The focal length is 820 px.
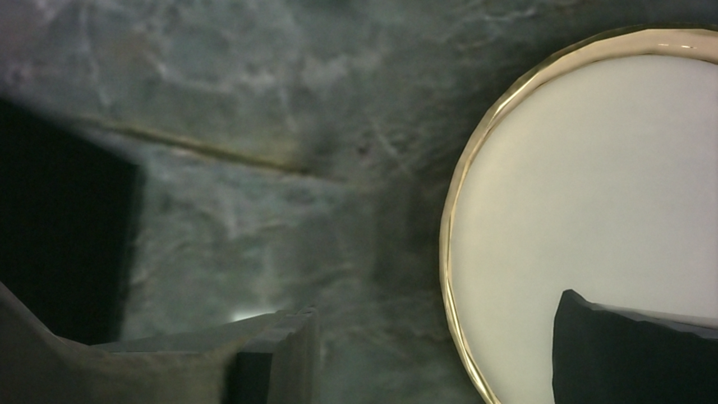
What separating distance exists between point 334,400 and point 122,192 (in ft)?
0.180

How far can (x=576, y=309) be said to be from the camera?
3.73 inches

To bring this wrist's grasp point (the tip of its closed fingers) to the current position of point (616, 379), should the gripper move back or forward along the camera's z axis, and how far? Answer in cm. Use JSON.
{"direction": "back", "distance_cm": 2.2}

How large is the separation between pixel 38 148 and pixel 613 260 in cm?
10.7

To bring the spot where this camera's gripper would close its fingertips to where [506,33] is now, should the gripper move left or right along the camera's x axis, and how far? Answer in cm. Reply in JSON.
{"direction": "right", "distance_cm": 2.0}

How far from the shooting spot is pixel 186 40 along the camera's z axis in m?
0.163

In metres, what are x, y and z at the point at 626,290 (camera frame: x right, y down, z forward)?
(0.050, 0.017, 0.153)

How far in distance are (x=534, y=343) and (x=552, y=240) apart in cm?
1.9

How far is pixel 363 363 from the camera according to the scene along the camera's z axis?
155 mm

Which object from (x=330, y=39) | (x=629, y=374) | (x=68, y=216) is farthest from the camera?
(x=330, y=39)

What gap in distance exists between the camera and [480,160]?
0.157m

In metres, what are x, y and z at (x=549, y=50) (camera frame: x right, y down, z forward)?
(0.038, -0.030, 0.162)

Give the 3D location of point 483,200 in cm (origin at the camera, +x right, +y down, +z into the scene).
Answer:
(2.4, 0.0, 15.6)

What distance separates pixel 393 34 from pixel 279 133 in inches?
1.19

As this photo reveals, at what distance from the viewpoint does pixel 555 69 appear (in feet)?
0.506

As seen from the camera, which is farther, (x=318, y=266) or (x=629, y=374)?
(x=318, y=266)

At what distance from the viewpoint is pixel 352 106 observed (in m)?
0.161

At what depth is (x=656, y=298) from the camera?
0.502 feet

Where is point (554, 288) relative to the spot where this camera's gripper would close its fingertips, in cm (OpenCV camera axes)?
(2.7, 0.4, 5.1)

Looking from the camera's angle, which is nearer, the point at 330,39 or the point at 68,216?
the point at 68,216

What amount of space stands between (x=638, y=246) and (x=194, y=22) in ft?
0.317

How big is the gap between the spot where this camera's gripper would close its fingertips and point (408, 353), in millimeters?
55

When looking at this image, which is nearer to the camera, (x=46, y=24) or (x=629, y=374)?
(x=629, y=374)

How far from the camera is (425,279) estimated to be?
0.157 metres

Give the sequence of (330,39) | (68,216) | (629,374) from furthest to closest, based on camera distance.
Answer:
(330,39)
(68,216)
(629,374)

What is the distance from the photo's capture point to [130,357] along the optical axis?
0.106 feet
